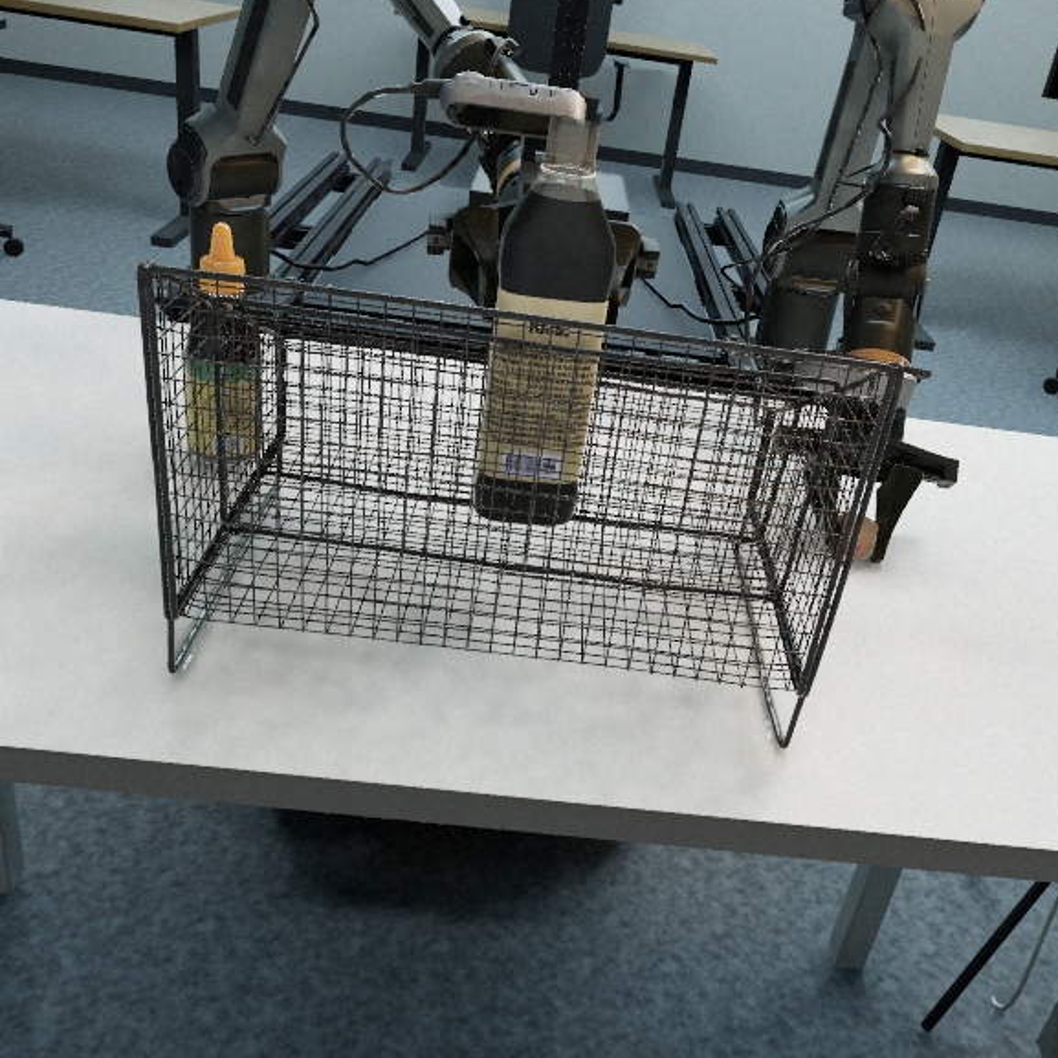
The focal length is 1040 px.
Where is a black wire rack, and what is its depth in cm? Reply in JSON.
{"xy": [149, 338], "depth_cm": 48.2}
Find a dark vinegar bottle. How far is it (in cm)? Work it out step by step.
Position in the image: (558, 253)
Edges: (513, 210), (608, 223)
Span in pixels = √((608 - 513)² + (223 - 210)²) = 96 px
True span ≈ 5.2 cm
Depth = focal length × true span / span in pixels = 1040 × 5.2 / 96 = 56.3 cm
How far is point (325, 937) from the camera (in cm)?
129.7
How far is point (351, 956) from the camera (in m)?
1.280
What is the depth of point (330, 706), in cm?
57.6
